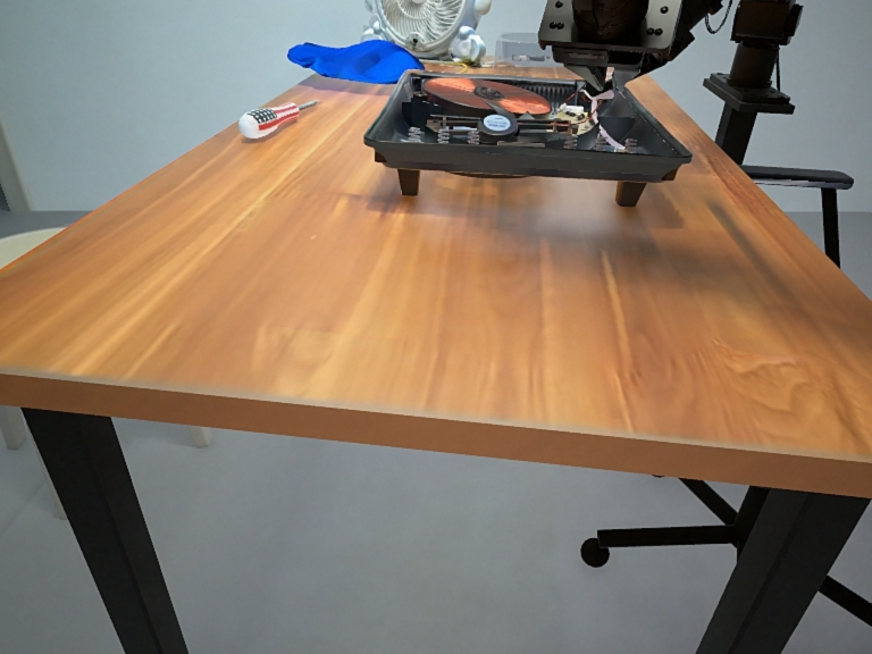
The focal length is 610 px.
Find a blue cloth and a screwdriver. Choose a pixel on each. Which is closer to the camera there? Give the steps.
Blue cloth: at (358, 64), depth ~ 94.6 cm
Screwdriver: at (261, 123), depth ~ 68.7 cm
Depths: 68.7 < 94.6
Answer: screwdriver
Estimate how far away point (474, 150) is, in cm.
49.7
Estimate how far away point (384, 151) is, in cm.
50.8
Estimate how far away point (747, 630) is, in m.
0.41
